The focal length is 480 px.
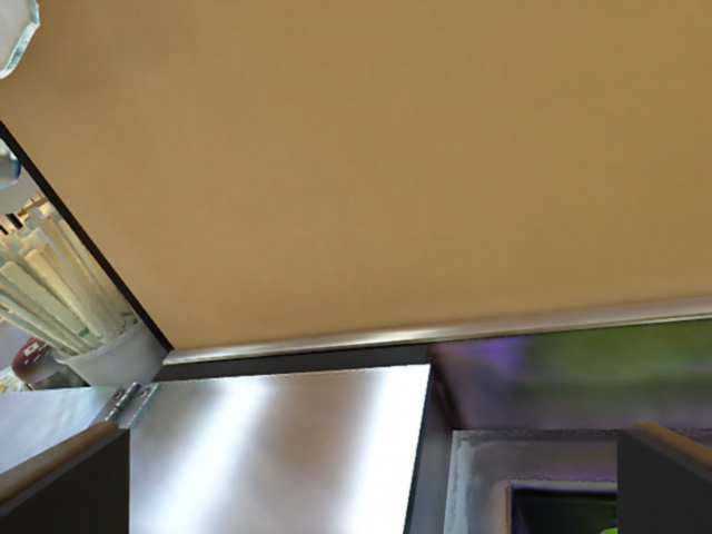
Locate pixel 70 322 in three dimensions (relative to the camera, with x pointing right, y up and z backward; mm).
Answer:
(-224, -43, -373)

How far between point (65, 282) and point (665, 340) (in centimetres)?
39.7

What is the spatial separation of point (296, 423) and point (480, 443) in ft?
0.442

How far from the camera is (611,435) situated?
11.68 inches

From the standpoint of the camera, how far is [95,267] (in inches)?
14.95

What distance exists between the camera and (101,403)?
1.163 feet

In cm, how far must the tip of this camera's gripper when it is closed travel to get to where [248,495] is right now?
17.9

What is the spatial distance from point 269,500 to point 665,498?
20.0 cm

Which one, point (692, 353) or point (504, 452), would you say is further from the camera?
point (504, 452)

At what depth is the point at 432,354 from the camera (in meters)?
0.299

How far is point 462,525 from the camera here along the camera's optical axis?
28.4 centimetres

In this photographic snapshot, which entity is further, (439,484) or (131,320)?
(131,320)

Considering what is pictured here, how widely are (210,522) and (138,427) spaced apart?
0.110m

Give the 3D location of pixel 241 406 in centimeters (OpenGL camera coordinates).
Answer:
(-7.1, -8.7, -29.6)

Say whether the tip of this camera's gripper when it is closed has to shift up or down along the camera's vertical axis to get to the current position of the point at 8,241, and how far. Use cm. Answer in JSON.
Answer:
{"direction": "up", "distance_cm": 6.2}

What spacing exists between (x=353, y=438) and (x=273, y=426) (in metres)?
0.053

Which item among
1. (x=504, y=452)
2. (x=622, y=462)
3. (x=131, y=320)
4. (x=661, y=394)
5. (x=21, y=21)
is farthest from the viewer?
(x=131, y=320)

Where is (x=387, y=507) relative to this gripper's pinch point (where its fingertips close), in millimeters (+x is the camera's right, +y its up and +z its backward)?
(10, -62, -122)

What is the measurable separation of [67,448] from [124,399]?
0.973 ft

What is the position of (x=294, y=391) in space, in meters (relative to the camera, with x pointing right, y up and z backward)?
(-0.038, -0.076, -0.290)

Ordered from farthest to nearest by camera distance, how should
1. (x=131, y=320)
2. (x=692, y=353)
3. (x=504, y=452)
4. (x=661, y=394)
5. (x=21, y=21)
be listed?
1. (x=131, y=320)
2. (x=504, y=452)
3. (x=661, y=394)
4. (x=692, y=353)
5. (x=21, y=21)

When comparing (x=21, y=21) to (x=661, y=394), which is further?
(x=661, y=394)

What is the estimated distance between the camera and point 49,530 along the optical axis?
0.063 metres

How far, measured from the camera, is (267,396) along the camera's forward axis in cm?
29.5

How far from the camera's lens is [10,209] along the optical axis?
1.219 feet

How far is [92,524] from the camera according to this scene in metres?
0.074

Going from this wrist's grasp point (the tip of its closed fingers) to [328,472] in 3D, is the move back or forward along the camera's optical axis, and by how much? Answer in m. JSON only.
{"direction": "forward", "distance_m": 0.148}
